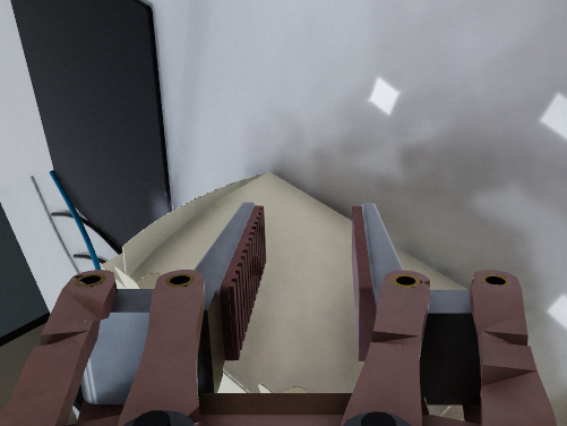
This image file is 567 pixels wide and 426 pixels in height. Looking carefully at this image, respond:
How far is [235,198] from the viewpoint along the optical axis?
23.7 cm

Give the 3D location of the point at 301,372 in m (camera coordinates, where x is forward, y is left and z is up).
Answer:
(0.159, -0.005, -0.045)

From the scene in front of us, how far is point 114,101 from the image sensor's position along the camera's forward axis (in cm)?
34.0

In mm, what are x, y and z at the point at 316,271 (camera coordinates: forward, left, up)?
(198, -12, -21)

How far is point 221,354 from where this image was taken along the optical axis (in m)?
0.128

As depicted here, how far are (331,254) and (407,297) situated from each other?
0.099 metres

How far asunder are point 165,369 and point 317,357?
8.2 cm

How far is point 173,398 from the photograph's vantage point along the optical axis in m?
0.082

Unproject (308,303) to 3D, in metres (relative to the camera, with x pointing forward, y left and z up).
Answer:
(0.184, -0.008, -0.030)

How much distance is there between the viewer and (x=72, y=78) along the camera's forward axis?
37.4cm

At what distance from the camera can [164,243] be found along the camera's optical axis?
0.217 m

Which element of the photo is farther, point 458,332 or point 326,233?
point 326,233

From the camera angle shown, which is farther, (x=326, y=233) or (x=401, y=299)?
(x=326, y=233)

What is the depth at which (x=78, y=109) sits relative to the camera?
389mm

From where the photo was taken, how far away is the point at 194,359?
9.1 centimetres

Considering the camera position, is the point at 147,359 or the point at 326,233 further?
the point at 326,233

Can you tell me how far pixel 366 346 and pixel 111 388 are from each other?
0.055 metres

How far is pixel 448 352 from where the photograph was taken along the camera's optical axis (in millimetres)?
112

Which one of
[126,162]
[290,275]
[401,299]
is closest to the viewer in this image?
[401,299]

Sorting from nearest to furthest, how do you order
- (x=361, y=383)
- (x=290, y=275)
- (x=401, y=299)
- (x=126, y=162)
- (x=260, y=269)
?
(x=361, y=383) < (x=401, y=299) < (x=260, y=269) < (x=290, y=275) < (x=126, y=162)

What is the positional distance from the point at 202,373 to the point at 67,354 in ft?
0.106

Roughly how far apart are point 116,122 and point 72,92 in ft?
0.181
